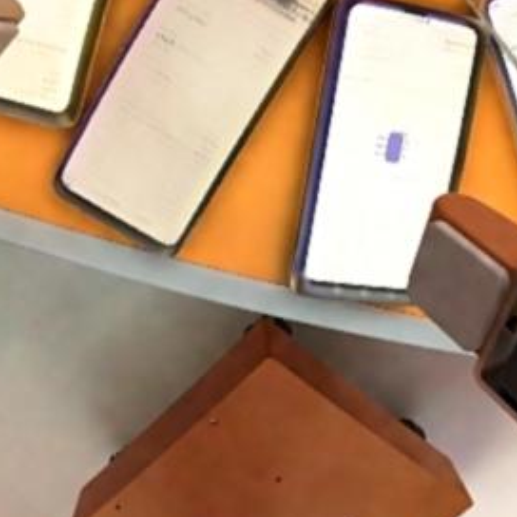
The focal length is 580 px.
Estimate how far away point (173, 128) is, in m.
0.294
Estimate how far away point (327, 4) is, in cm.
29.1
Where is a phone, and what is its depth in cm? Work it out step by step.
Pixel: (172, 61)
Edges: (124, 43), (256, 124)
Span in the image = √((256 − 124)² + (124 − 43)²) = 155 px
Actual span ≈ 8.0 cm
Distance = focal length × actual span / span in the image = 580 × 8.0 / 155 = 29.9 cm
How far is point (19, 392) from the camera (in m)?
1.210
